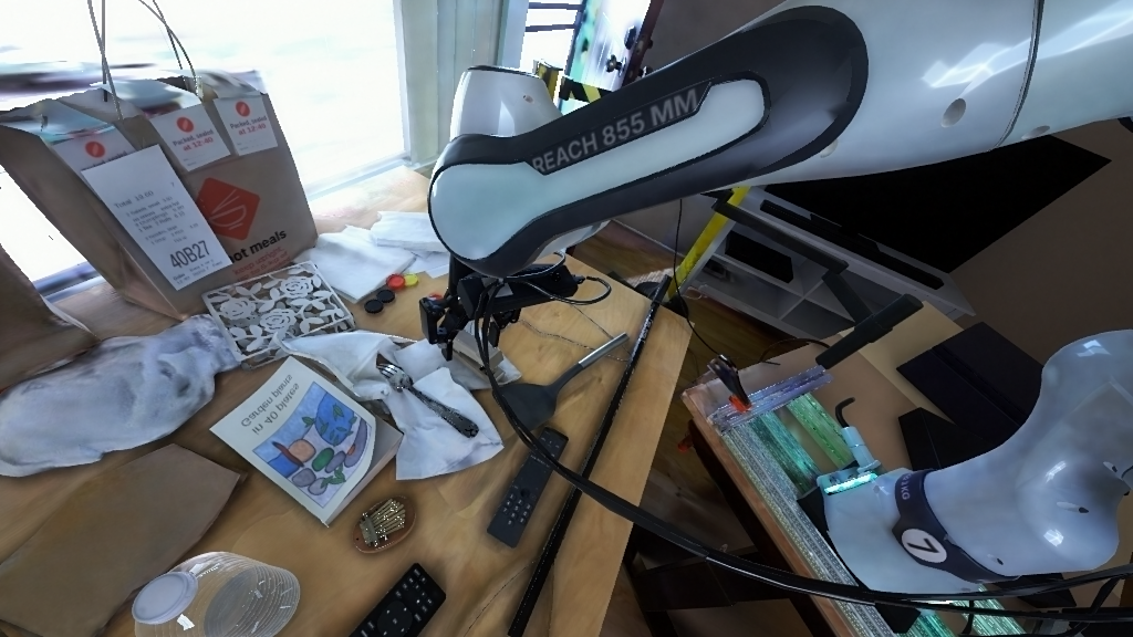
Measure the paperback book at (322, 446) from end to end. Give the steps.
Real size ≈ 20.2 cm
Edge pixels: (256, 391), (368, 483)
Apparent size = √((368 - 256)² + (483 - 391)²) = 145 px
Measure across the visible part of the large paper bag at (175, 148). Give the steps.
Real size ≈ 31.5 cm
Edge pixels: (75, 249), (243, 80)
Apparent size = √((243 - 75)² + (249 - 80)²) = 238 px
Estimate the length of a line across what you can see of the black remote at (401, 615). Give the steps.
Real size ≈ 5.5 cm
Edge pixels: (382, 598), (420, 632)
Apparent size = √((420 - 382)² + (632 - 598)²) = 51 px
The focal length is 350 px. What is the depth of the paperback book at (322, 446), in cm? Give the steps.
Depth = focal length × real size / apparent size = 350 × 20.2 / 145 = 48.8 cm
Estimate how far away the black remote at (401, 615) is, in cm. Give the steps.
Depth = focal length × real size / apparent size = 350 × 5.5 / 51 = 37.7 cm
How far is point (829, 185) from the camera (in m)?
1.640
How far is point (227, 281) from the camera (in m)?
0.573
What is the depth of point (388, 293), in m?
0.675
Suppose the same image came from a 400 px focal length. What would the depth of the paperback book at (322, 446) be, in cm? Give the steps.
Depth = focal length × real size / apparent size = 400 × 20.2 / 145 = 55.7 cm
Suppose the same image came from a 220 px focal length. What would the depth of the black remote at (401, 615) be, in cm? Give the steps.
Depth = focal length × real size / apparent size = 220 × 5.5 / 51 = 23.7 cm
